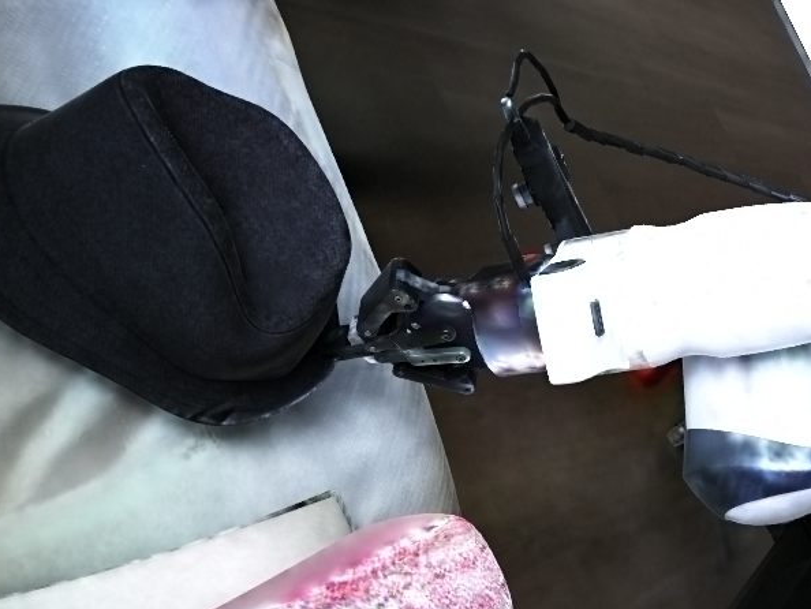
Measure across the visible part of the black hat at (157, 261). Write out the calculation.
Real span ~ 19.9 cm
Edges: (157, 65), (157, 406)
Span in pixels = 406 - 65 = 341 px
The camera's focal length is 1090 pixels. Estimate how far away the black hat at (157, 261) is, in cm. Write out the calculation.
Distance from the camera = focal length * real span / span in pixels = 1090 * 19.9 / 341 = 63.6 cm
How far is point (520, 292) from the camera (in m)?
0.672
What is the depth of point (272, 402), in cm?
72.3
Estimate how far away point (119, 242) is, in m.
0.622
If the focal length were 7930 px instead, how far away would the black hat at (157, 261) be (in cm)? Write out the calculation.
Distance from the camera = focal length * real span / span in pixels = 7930 * 19.9 / 341 = 462.8 cm
